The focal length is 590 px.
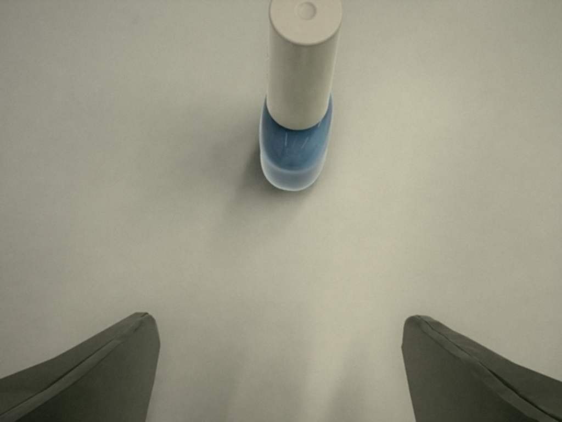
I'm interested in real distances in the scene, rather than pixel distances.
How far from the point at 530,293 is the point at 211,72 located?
0.132 m

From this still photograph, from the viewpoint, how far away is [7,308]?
19.1cm

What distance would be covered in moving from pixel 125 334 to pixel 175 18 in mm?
140

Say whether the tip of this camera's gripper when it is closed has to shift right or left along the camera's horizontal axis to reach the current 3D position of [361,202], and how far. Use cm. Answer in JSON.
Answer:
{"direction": "right", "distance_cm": 2.7}

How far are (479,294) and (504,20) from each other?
101 millimetres

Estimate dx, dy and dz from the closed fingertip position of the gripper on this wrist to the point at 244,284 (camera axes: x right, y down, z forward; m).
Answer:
(-0.012, 0.005, 0.063)

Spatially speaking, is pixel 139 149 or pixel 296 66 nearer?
pixel 296 66

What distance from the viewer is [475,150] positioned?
20.4 cm

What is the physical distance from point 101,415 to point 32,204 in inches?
4.78

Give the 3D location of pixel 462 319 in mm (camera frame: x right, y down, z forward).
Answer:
(59, 35, 191)

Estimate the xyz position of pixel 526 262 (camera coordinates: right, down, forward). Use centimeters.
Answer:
(8.1, 1.7, 19.5)

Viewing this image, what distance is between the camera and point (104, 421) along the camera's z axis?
0.321ft

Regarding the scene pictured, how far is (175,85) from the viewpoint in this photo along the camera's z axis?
209 millimetres

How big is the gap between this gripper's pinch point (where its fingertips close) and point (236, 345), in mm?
65

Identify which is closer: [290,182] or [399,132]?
[290,182]

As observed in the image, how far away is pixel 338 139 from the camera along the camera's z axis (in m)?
0.205

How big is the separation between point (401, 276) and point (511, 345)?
0.134 ft

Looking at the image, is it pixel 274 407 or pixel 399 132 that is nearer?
pixel 274 407

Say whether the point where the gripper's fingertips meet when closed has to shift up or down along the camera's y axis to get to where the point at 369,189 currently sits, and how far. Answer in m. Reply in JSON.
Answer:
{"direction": "up", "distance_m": 0.026}

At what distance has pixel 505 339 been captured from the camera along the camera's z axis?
189 millimetres

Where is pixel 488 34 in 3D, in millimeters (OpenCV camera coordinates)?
(75, -64, 214)

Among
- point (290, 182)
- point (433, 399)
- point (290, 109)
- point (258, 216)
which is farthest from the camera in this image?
point (258, 216)

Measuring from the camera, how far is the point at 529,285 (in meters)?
0.193

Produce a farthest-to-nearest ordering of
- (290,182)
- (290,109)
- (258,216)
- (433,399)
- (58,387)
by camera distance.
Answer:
(258,216)
(290,182)
(290,109)
(433,399)
(58,387)

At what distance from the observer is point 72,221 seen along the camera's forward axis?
0.197 meters

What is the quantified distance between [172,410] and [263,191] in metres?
0.076

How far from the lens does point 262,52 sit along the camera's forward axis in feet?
0.696
